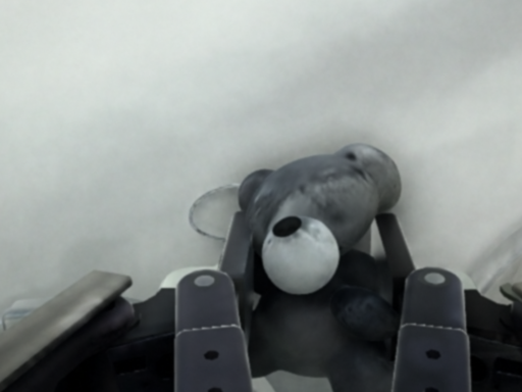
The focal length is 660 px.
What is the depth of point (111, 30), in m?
0.187
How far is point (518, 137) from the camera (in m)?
0.191
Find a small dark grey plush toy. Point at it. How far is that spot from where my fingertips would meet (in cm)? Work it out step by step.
Where the fingertips would meet: at (315, 245), depth: about 18.3 cm
Small dark grey plush toy: at (315, 224), depth: about 15.0 cm
Ahead = object depth - fingertip depth = 15.0 - 18.3 = -3.3 cm
Right of the fingertips: about -0.1 cm
Down from the fingertips: about -1.1 cm
Total distance = sqrt(ahead^2 + right^2 + down^2) = sqrt((-3.3)^2 + (-0.1)^2 + (-1.1)^2) = 3.5 cm
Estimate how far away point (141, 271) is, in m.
0.193
